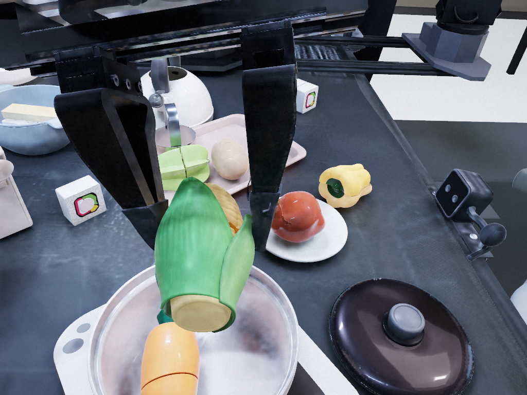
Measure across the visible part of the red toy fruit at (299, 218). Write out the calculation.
Physical size ≈ 5.1 cm
Edge pixels: (293, 242), (307, 192)
Size in the image = √((307 - 293)² + (242 - 192)²) = 52 px
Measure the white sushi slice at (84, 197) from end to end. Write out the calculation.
Physical size ≈ 4.3 cm
Edge pixels: (61, 208), (101, 191)
Size in the image = √((101 - 61)² + (208 - 191)²) = 43 px
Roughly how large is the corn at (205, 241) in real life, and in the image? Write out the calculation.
Physical size ≈ 6.6 cm
Edge pixels: (179, 326), (223, 188)
Size in the image = √((223 - 179)² + (326 - 188)²) = 145 px
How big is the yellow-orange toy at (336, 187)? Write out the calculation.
Physical size ≈ 5.9 cm
Edge pixels: (318, 190), (369, 182)
Size in the image = √((369 - 318)² + (190 - 182)²) = 52 px
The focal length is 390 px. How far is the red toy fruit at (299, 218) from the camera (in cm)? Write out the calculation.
Depth = focal length × physical size / size in the image = 390 × 5.1 / 52 = 38.2 cm
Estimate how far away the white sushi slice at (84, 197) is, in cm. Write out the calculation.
Depth = focal length × physical size / size in the image = 390 × 4.3 / 43 = 39.0 cm
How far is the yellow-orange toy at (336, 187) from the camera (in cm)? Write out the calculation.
Depth = focal length × physical size / size in the image = 390 × 5.9 / 52 = 44.2 cm
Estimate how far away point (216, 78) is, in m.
0.72
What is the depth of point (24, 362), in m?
0.29
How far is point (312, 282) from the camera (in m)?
0.37
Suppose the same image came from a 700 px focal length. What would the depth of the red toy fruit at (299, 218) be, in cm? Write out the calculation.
Depth = focal length × physical size / size in the image = 700 × 5.1 / 52 = 68.7 cm
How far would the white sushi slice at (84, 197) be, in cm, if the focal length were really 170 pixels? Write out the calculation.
Depth = focal length × physical size / size in the image = 170 × 4.3 / 43 = 17.0 cm
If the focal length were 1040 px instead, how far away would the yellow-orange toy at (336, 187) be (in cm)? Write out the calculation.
Depth = focal length × physical size / size in the image = 1040 × 5.9 / 52 = 118.0 cm
